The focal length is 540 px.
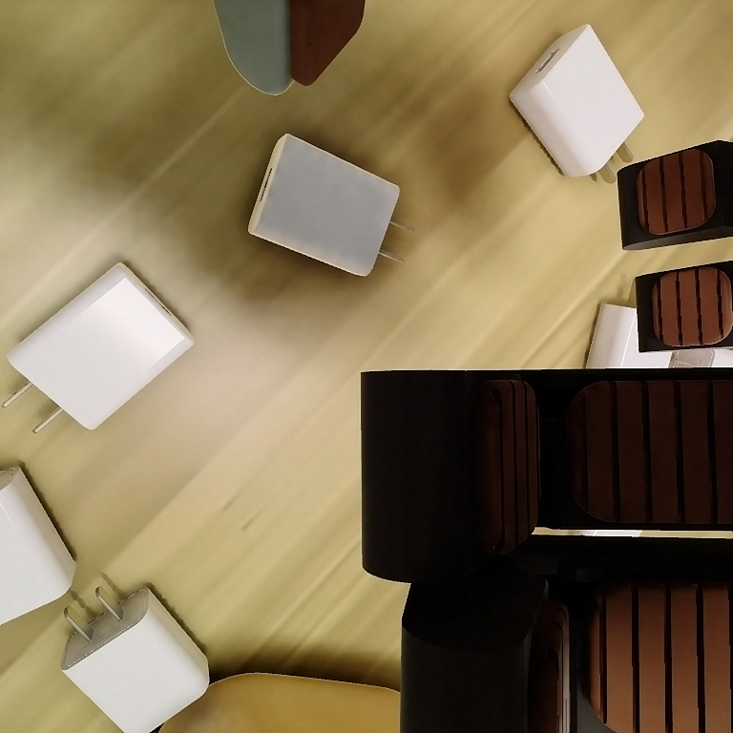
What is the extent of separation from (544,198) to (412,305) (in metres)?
0.081

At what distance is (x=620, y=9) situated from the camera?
0.795ft

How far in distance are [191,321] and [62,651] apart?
145 millimetres

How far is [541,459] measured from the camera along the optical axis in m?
0.073

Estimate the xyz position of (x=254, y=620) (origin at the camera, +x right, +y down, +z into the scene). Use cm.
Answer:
(-5.1, 11.6, 24.8)

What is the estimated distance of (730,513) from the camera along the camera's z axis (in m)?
0.066

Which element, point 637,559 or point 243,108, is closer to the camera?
point 637,559

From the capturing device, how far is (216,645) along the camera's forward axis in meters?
0.244

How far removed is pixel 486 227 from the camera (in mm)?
244

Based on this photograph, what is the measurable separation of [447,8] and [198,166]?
11.8 centimetres

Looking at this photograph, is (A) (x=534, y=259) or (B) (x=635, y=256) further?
(B) (x=635, y=256)

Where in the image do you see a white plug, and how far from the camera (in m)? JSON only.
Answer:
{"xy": [557, 90], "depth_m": 0.215}

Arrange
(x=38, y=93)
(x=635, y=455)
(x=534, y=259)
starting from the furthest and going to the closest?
(x=534, y=259) > (x=38, y=93) > (x=635, y=455)

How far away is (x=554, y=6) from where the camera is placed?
0.759 ft

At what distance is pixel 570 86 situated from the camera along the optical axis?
0.217 m

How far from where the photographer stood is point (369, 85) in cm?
21.2

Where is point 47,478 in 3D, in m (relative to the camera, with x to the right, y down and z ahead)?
(-0.120, 0.042, 0.204)

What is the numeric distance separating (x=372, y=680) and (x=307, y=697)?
4.9 centimetres
